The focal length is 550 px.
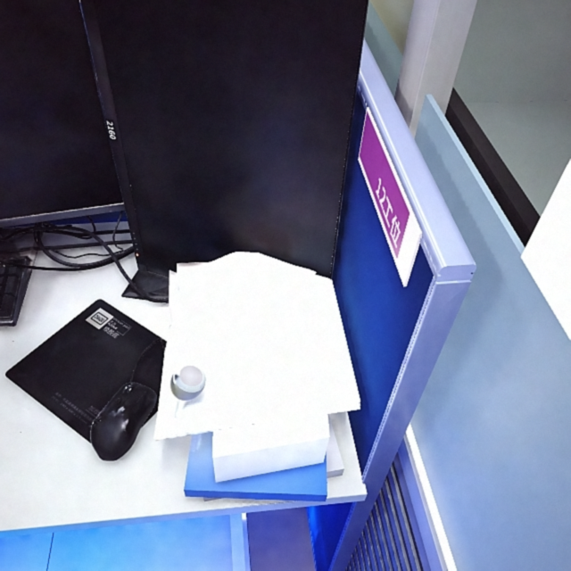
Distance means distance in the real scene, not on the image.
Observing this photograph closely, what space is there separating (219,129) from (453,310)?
1.391 feet

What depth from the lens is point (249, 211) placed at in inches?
32.92

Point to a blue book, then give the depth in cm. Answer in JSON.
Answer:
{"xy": [290, 488], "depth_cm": 73.3}

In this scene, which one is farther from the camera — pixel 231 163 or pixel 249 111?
pixel 231 163

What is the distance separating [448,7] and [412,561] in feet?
2.317

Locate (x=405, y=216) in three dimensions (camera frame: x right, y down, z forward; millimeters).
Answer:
(116, -67, 531)

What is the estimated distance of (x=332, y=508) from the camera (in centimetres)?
106.1

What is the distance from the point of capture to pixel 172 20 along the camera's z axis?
0.671 metres

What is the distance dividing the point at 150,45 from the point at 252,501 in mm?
625

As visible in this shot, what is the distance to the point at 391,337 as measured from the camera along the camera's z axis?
2.009 ft

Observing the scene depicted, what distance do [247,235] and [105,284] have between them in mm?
322

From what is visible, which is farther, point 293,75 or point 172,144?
point 172,144

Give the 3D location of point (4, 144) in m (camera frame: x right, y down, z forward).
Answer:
(-0.419, -0.211, 0.821)

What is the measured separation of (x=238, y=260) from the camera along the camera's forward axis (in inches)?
34.86

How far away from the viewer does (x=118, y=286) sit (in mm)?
1021

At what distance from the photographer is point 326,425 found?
2.324 feet

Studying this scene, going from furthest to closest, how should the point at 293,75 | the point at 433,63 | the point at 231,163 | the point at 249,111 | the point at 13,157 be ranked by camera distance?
1. the point at 13,157
2. the point at 231,163
3. the point at 249,111
4. the point at 293,75
5. the point at 433,63

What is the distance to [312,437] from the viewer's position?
0.696m

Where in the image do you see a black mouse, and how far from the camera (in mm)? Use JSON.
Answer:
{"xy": [131, 417], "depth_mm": 803}
